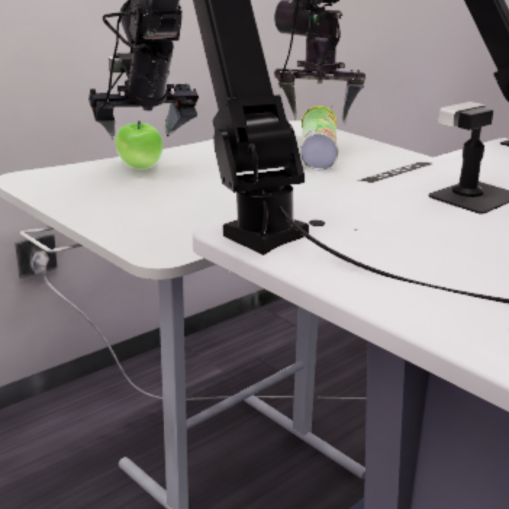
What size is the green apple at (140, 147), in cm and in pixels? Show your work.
Actual size ≈ 8.4 cm
Edge pixels: (128, 123), (150, 167)
Apparent size = √((150 − 128)² + (167 − 123)²) = 49 px
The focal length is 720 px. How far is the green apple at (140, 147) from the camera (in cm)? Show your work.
Depth = focal length × actual size / apparent size = 720 × 8.4 / 49 = 123.4 cm
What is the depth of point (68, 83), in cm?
152.8
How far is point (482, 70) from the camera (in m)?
2.668
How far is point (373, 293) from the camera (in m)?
0.670
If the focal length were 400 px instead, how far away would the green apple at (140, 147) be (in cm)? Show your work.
Depth = focal length × actual size / apparent size = 400 × 8.4 / 49 = 68.6 cm
